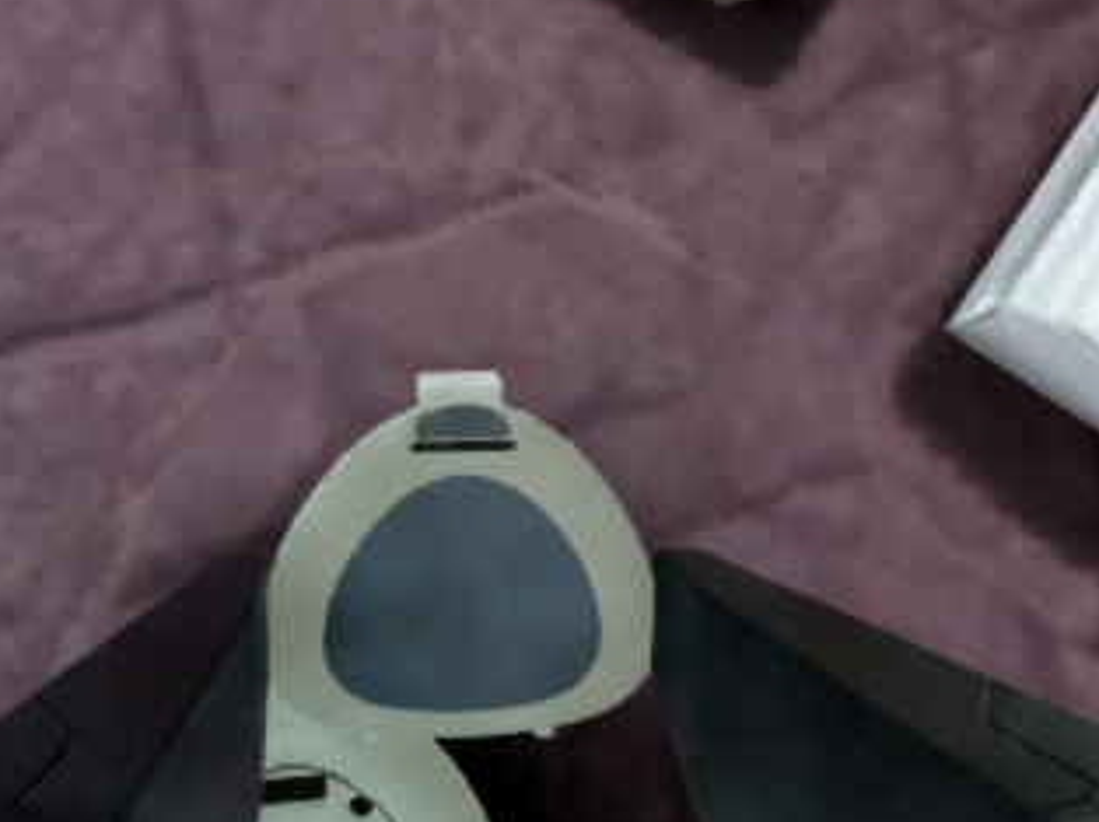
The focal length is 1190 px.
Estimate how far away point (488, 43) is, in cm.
16.6
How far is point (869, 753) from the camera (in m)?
0.071
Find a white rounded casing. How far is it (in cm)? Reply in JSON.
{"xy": [530, 603], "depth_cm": 10.6}
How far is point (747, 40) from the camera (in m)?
0.165
